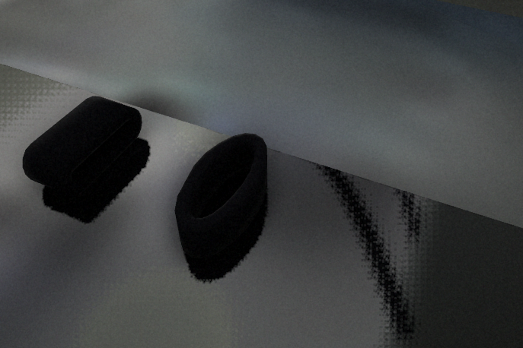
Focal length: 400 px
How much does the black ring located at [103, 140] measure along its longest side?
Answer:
3.6 centimetres
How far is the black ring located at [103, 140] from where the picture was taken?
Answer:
12.6 centimetres
